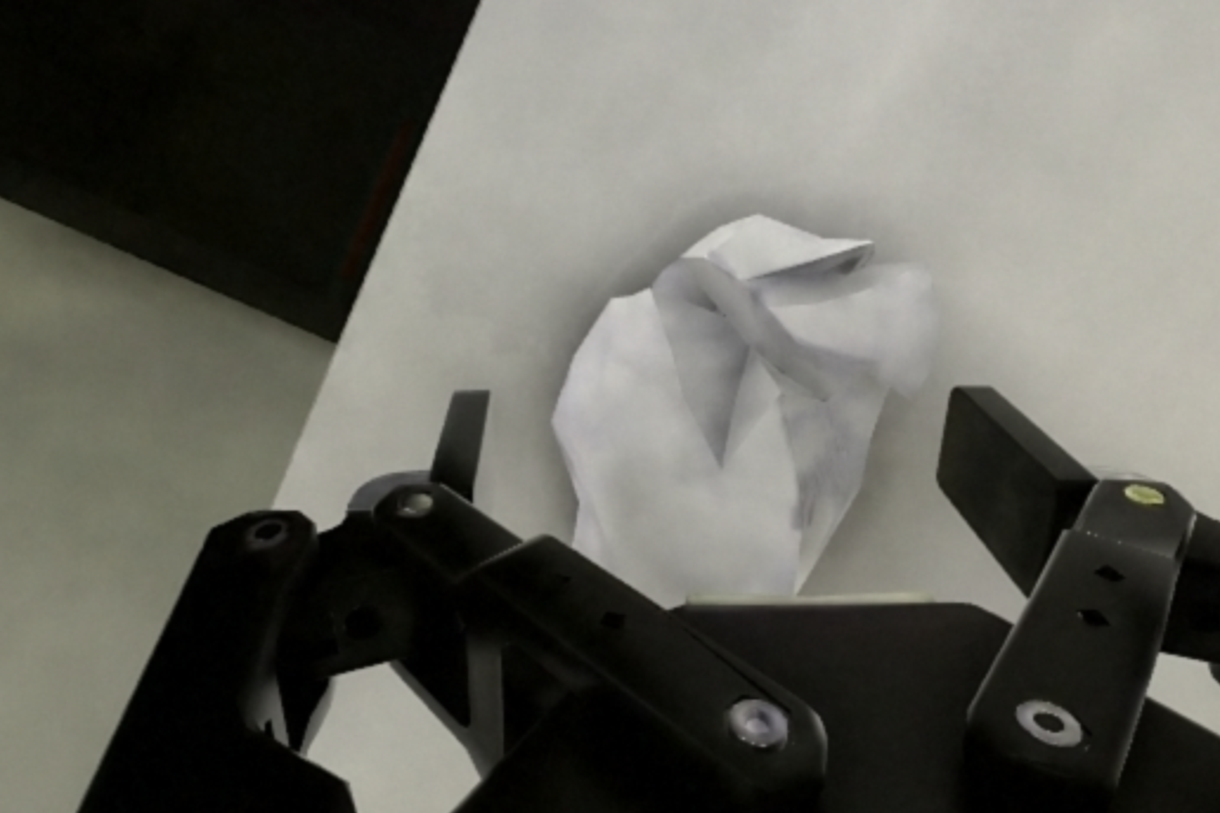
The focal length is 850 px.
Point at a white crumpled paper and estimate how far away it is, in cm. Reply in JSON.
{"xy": [776, 372], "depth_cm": 16.5}
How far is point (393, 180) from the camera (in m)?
1.04
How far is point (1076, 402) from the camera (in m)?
0.20
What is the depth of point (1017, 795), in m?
0.07
